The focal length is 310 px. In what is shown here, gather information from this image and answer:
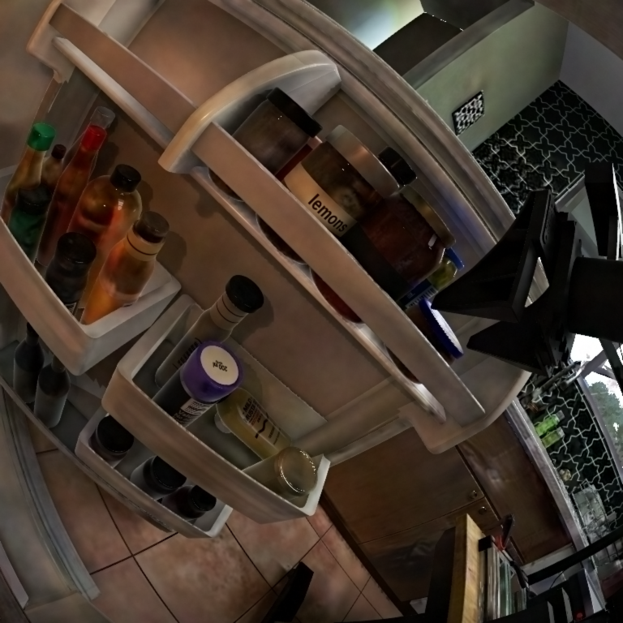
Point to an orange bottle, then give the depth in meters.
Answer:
[126,281], 0.278 meters

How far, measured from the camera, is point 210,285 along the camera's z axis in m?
0.397

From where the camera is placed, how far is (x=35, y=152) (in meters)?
0.199

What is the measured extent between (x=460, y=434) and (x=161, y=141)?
0.368 metres

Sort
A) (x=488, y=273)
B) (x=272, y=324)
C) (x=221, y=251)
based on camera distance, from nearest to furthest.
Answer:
(x=488, y=273) < (x=221, y=251) < (x=272, y=324)

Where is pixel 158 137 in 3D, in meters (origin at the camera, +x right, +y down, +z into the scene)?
(-0.125, -0.142, 0.207)

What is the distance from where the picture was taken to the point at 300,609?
0.756 meters

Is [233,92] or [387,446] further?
[387,446]

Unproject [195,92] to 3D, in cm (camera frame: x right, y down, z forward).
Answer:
(-13.7, -25.9, 29.0)

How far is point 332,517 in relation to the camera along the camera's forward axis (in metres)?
1.176

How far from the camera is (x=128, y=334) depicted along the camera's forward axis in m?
0.355

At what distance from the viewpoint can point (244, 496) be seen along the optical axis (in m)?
0.319

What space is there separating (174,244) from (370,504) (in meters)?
1.176

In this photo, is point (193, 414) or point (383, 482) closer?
point (193, 414)

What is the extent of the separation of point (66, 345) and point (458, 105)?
1.494 metres

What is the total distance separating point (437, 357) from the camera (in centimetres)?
23.1

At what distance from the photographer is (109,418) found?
391 millimetres

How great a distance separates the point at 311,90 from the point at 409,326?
222mm
